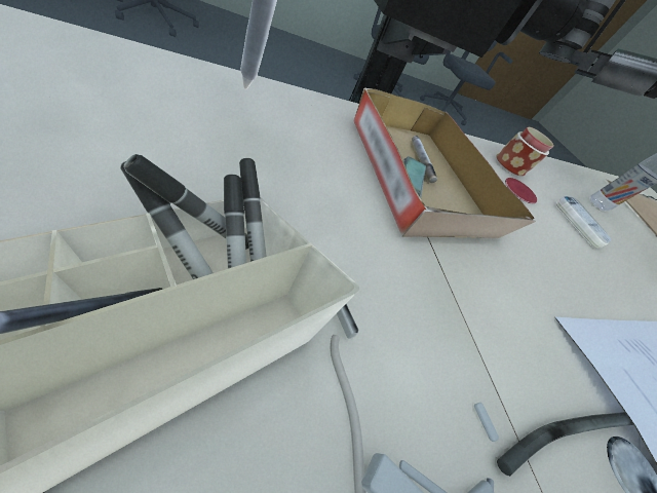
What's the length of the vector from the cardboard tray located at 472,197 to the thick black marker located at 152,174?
approx 56.3 centimeters
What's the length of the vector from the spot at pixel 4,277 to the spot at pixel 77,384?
approx 10.5 centimeters
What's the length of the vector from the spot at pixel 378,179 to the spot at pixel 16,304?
approx 45.9 centimeters
